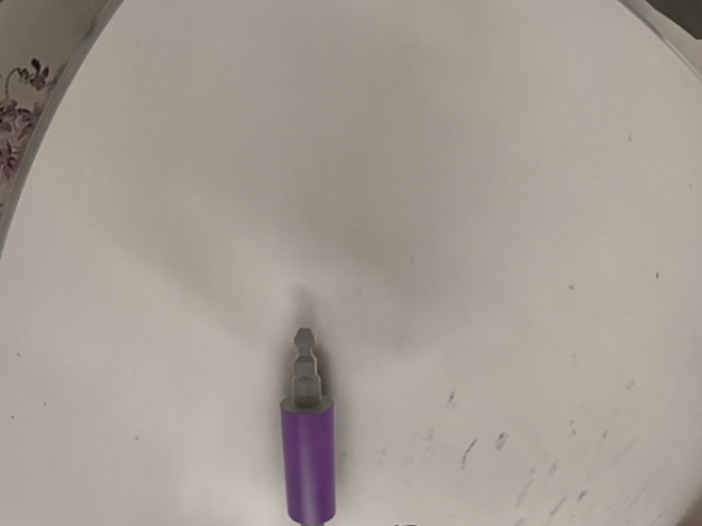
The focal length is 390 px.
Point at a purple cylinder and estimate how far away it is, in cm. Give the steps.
Position in the image: (308, 425)
Opposite edges: (281, 435), (335, 434)
Size in pixels = √((335 − 281)² + (435 − 434)²) = 54 px
Physical size ≈ 1.7 cm
Distance from the camera = focal length × physical size / size in pixels = 390 × 1.7 / 54 = 12.3 cm
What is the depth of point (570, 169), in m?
0.121
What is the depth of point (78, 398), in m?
0.132
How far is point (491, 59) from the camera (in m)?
0.115
